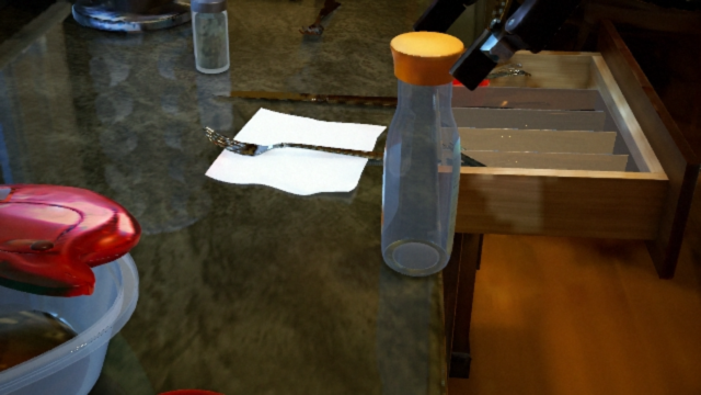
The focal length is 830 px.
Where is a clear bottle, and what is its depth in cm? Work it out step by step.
Position in the image: (414, 237)
Opposite edges: (383, 176), (458, 181)
Apparent size = sqrt((458 - 383)^2 + (181 - 176)^2) = 75 px
Physical size ≈ 5.7 cm
Depth = focal length * physical size / apparent size = 830 * 5.7 / 75 = 63.1 cm
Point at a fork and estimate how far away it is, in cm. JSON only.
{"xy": [251, 149], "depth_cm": 83.6}
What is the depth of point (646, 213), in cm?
100.8
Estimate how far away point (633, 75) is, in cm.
116.3
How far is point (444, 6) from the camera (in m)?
0.62
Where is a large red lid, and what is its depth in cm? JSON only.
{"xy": [78, 219], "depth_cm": 53.5}
